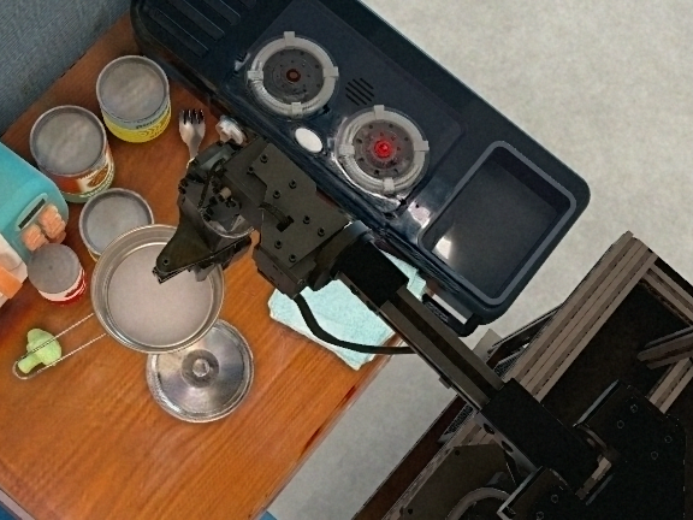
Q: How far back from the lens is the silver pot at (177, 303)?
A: 79.1 cm, roughly.
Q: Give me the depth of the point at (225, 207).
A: Its depth is about 63.7 cm.
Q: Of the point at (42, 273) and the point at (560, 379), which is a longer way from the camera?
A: The point at (560, 379) is deeper.
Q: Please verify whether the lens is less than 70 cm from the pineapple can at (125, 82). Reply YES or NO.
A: NO
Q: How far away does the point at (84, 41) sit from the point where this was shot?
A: I'd estimate 103.5 cm.
